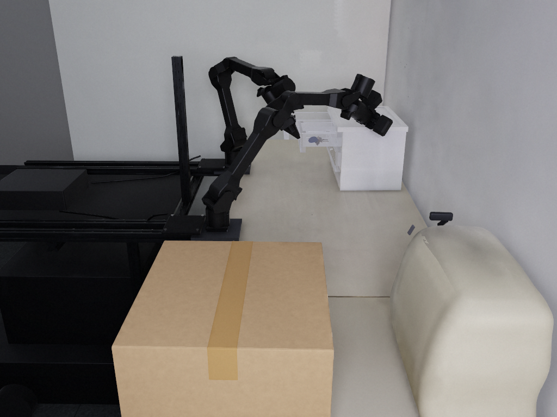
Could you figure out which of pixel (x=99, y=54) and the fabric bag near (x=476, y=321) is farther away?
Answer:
pixel (x=99, y=54)
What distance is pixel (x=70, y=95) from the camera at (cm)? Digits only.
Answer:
254
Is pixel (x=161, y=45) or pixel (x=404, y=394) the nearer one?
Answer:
pixel (x=404, y=394)
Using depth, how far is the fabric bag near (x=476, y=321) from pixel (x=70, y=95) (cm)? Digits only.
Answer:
227
